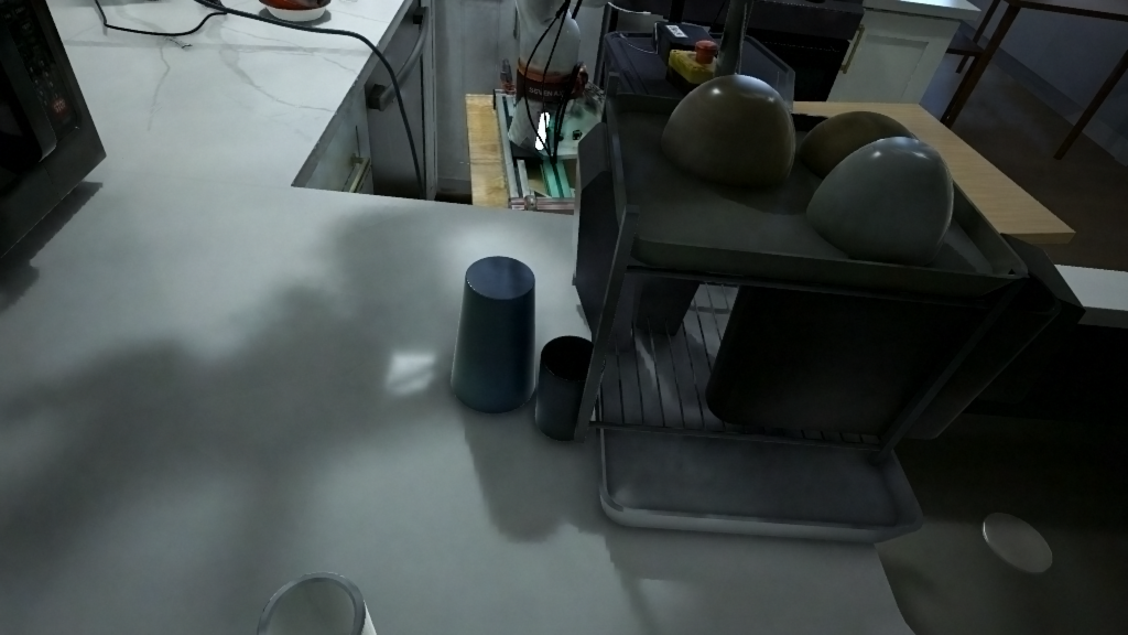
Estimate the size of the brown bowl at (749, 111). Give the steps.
Actual size ≈ 10.1 cm
Edges: (674, 110), (795, 150)
Size in pixels = sqrt((795 - 674)^2 + (150 - 110)^2) = 127 px
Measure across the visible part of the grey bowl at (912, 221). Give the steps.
Actual size ≈ 8.7 cm
Edges: (831, 171), (948, 229)
Size in pixels = sqrt((948 - 831)^2 + (229 - 171)^2) = 131 px
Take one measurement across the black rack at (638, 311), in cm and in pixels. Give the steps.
Actual size ≈ 43.0 cm
Edges: (578, 296), (1072, 330)
Size in pixels = sqrt((1072 - 578)^2 + (330 - 296)^2) = 495 px
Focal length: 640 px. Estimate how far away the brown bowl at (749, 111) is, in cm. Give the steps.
Depth = focal length * actual size / size in pixels = 640 * 10.1 / 127 = 50.9 cm
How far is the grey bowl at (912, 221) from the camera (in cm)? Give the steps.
Depth = focal length * actual size / size in pixels = 640 * 8.7 / 131 = 42.5 cm
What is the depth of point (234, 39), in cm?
115.2
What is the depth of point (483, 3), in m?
1.96
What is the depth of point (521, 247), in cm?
79.6
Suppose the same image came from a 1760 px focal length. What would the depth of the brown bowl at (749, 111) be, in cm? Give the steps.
Depth = focal length * actual size / size in pixels = 1760 * 10.1 / 127 = 140.0 cm
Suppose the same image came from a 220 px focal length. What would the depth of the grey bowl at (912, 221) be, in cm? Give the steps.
Depth = focal length * actual size / size in pixels = 220 * 8.7 / 131 = 14.6 cm
